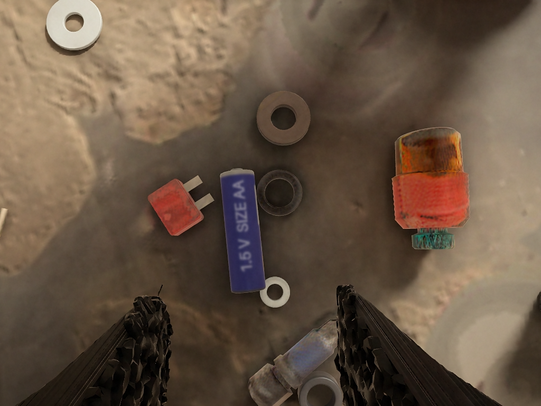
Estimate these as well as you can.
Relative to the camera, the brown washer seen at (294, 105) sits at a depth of 0.20 m.
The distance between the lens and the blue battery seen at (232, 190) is 0.19 m.
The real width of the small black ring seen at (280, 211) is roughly 0.02 m.
